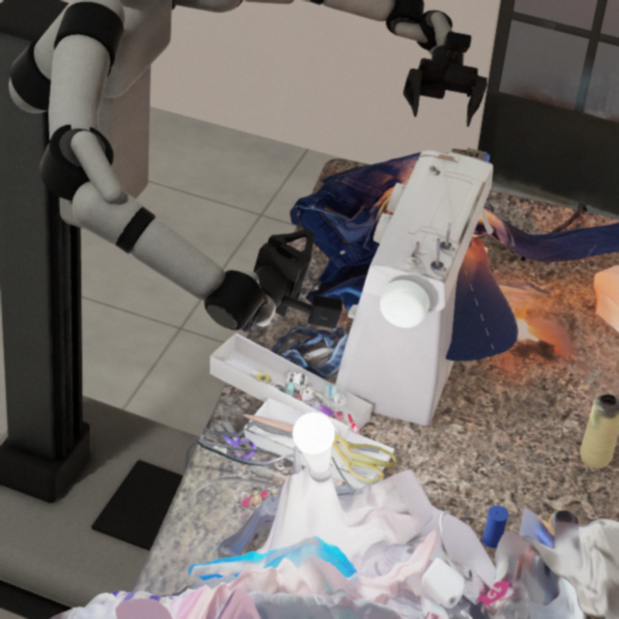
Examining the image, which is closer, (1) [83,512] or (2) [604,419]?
(2) [604,419]

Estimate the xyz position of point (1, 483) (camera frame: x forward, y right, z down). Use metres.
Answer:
(3.333, -0.593, 0.334)

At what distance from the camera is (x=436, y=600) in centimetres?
226.9

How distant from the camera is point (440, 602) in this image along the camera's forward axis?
226.3 centimetres

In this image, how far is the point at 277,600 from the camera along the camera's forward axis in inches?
85.70

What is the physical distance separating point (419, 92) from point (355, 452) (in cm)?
70.3

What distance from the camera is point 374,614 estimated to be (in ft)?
7.271

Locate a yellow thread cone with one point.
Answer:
(602, 454)

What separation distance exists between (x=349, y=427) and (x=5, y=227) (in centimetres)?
74.5

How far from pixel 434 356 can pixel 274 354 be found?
10.77 inches

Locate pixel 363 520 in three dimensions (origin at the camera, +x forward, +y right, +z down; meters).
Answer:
(2.418, 0.075, 0.295)

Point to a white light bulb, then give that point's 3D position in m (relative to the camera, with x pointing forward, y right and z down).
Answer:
[310, 432], at (2.373, 0.002, 0.169)

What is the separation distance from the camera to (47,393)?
316.6 cm

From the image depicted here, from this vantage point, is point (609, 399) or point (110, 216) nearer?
point (110, 216)

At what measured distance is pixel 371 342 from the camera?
8.515 feet

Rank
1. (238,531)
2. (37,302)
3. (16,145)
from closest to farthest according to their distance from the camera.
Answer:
(238,531), (16,145), (37,302)

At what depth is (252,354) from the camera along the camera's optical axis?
2.730m

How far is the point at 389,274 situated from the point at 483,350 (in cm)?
25.4

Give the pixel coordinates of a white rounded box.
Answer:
(442, 584)

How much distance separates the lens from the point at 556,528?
2317 mm

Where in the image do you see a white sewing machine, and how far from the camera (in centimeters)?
(422, 222), 257.3 centimeters
